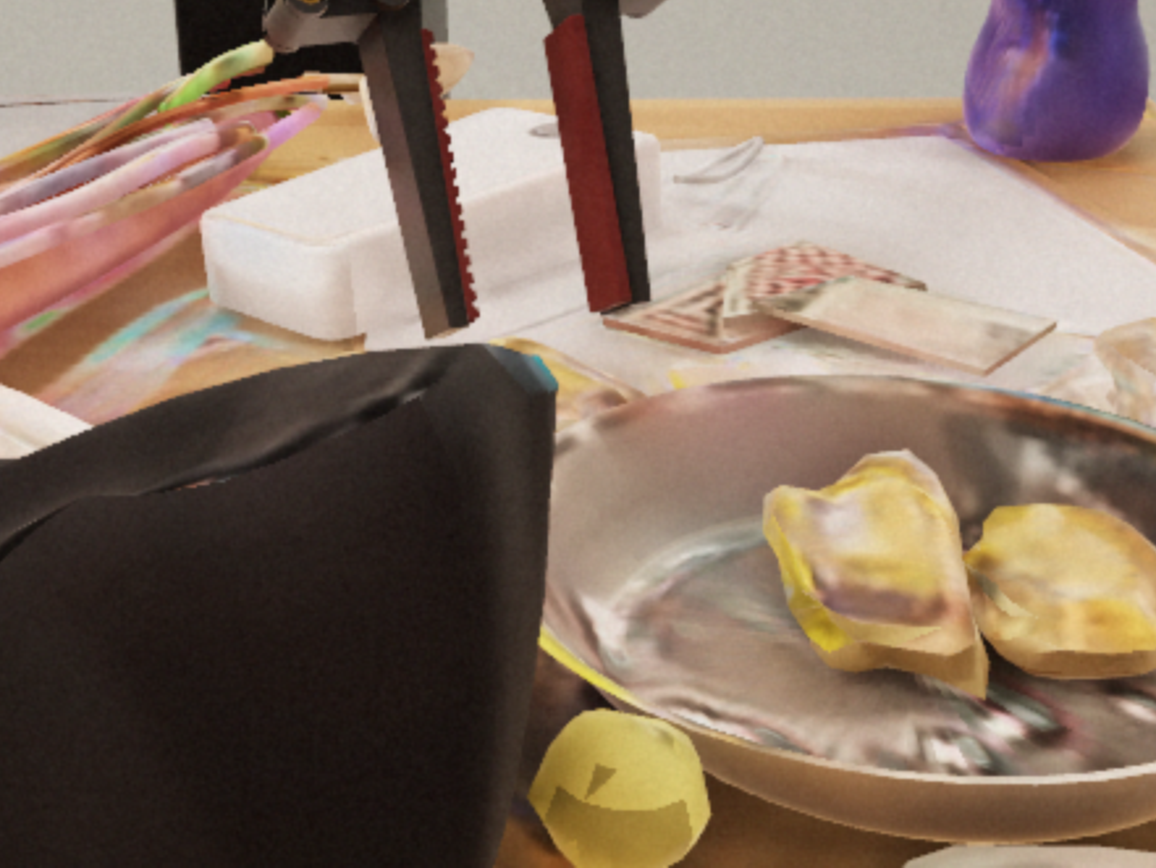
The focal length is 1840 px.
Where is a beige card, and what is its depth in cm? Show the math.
Pixel: (905, 331)
Endpoints: (776, 296), (1024, 349)
Span in pixels = √((1024 − 776)² + (349 − 296)²) = 254 px
Actual span ≈ 6.3 cm
Distance = focal length × actual span ÷ span in pixels = 1840 × 6.3 ÷ 254 = 45.6 cm
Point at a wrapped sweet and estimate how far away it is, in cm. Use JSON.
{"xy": [1125, 588], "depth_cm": 32.1}
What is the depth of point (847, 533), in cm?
34.1
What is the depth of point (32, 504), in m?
0.253
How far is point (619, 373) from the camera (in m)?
0.463
